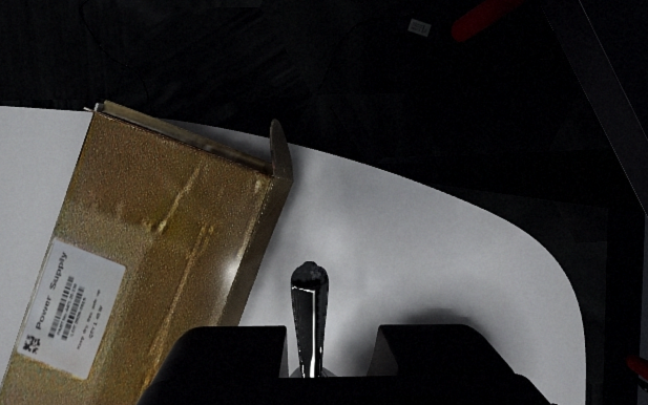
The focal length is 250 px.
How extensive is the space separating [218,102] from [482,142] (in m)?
1.040

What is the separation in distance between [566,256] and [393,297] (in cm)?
133.5

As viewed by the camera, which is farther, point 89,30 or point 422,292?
point 89,30

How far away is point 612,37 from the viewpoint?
0.416 feet

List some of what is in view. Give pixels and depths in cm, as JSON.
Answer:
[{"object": "metal utensil", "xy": [306, 298], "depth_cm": 13.2}]

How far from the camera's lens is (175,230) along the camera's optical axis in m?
0.147

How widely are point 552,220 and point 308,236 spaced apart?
1.327m

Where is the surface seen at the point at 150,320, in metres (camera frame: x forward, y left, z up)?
(0.151, 0.105, -0.070)

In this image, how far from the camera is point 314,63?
36.22 inches

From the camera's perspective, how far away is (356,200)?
22.3 cm

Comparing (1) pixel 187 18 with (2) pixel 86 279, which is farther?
(1) pixel 187 18

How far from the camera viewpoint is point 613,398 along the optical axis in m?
1.217

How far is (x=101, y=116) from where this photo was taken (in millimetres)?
141

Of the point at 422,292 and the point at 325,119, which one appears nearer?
the point at 422,292

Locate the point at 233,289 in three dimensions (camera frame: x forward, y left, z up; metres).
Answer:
(0.153, 0.056, -0.051)

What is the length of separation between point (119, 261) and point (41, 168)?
12.4 centimetres

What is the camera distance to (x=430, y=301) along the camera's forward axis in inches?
9.56

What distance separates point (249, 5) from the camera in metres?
0.865
